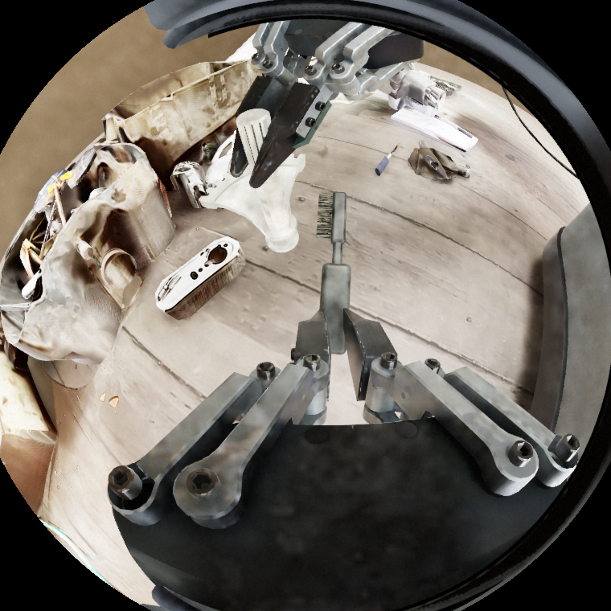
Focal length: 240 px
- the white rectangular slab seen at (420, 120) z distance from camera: 45.3 centimeters.
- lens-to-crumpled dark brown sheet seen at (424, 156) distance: 36.5 centimeters.
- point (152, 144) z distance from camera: 27.6 centimeters.
